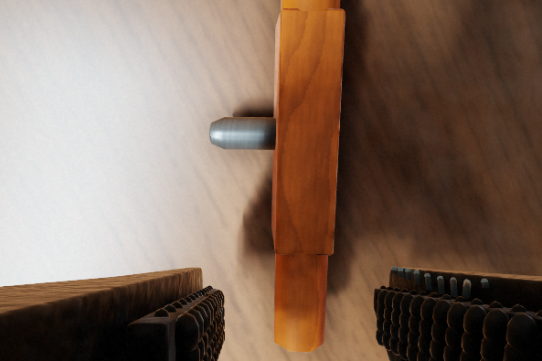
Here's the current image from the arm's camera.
Camera frame vertical offset sign from the gripper's centerline for the surface at column 370, row 353 = down
Tool tip up/down in camera frame to the surface at column 351, row 193 = up
sideways offset of the surface at column 370, row 353 from fingertips = 2.2 centimeters to the right
the surface at column 105, row 249 left or right of hand = left
the surface at column 370, row 353 offset from the fingertips along pointing direction = 1.9 centimeters
